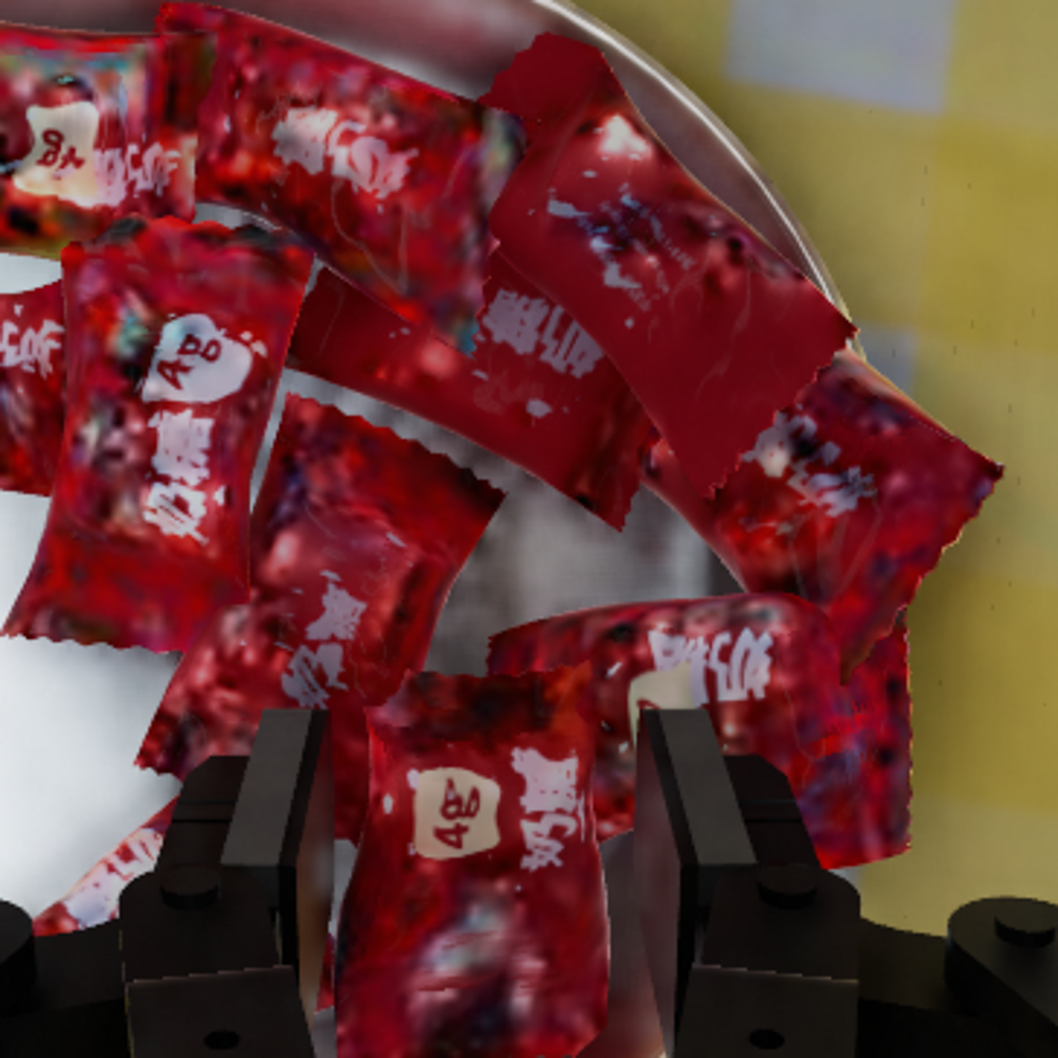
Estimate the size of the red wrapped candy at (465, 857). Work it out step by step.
True size ≈ 4.1 cm
Edge pixels: (457, 674), (475, 1057)
Size in pixels = √((475 − 457)² + (1057 − 674)²) = 383 px
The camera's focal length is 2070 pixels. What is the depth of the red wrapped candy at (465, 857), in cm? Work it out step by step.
Distance from the camera = focal length × true size / size in pixels = 2070 × 4.1 / 383 = 22.2 cm
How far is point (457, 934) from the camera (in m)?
0.214
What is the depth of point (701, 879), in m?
0.178
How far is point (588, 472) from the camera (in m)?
0.232
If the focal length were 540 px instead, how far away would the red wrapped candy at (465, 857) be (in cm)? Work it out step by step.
Distance from the camera = focal length × true size / size in pixels = 540 × 4.1 / 383 = 5.8 cm
